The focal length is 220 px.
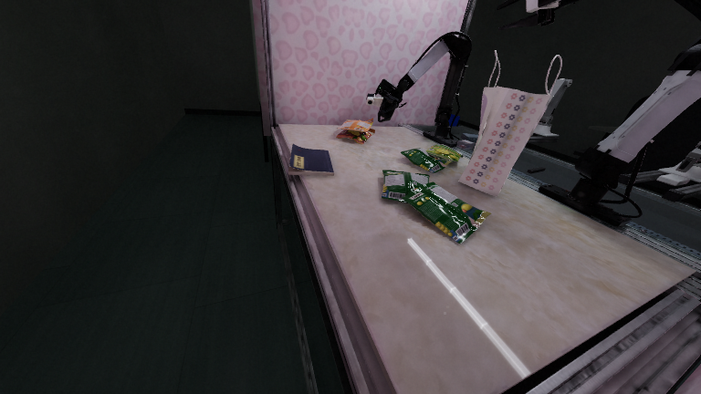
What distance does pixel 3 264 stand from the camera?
0.940m

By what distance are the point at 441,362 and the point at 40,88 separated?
2.151m

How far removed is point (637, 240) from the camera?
0.536 metres

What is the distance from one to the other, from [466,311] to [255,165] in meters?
2.422

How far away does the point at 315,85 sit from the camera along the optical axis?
3.561 ft

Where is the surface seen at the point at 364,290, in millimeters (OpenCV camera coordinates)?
(21, 139, 331)

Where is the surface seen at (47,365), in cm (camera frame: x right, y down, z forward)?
(-108.8, 60.4, 79.7)

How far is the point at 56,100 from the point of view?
1.282 m

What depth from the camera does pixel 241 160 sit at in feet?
7.972

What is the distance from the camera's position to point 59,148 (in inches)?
50.08

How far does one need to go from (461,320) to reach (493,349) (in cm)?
4.4

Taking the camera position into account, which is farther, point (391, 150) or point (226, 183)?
point (226, 183)

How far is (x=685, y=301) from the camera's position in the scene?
417 millimetres

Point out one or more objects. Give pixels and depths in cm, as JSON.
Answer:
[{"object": "yellow green snack bag", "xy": [444, 152], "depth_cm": 86.4}, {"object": "dark blue thin book", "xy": [298, 160], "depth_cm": 67.6}, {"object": "white paper bag", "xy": [502, 123], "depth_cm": 60.1}]

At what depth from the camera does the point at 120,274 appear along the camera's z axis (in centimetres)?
113.0

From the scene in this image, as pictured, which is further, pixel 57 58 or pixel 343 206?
pixel 57 58

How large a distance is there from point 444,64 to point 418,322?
1430 millimetres

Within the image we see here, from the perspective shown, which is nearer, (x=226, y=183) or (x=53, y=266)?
(x=53, y=266)
